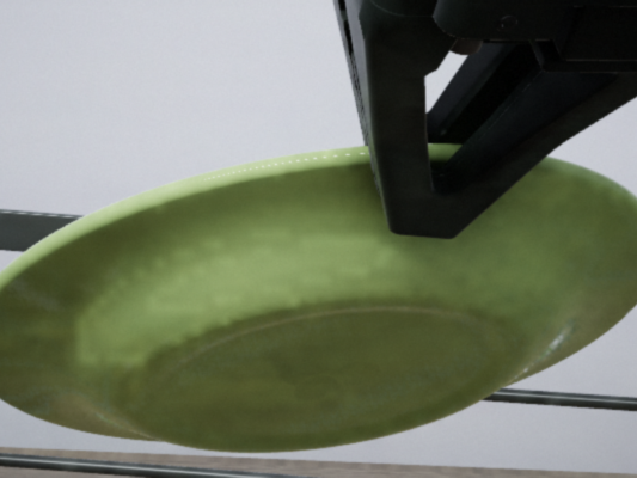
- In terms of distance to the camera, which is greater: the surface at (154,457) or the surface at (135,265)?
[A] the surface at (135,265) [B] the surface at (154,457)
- B
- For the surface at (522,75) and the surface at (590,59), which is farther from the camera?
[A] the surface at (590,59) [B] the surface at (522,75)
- B
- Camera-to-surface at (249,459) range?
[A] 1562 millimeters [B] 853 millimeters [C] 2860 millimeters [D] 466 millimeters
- B
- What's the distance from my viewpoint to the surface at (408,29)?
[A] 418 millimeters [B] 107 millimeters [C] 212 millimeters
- A
